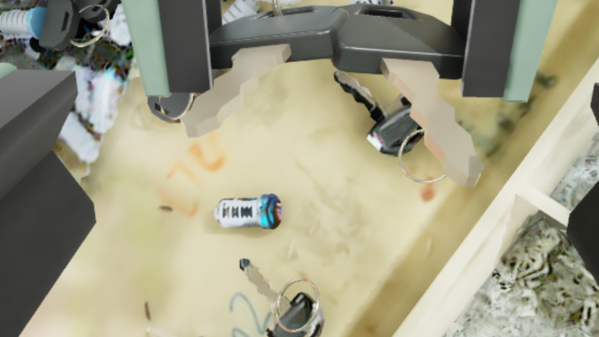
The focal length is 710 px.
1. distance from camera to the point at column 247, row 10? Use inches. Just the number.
13.6
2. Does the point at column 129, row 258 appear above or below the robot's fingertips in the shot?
below
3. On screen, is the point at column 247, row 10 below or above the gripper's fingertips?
above
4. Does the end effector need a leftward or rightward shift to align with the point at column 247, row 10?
left
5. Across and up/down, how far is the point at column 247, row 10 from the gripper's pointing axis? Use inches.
1.7 to the left and 1.1 down
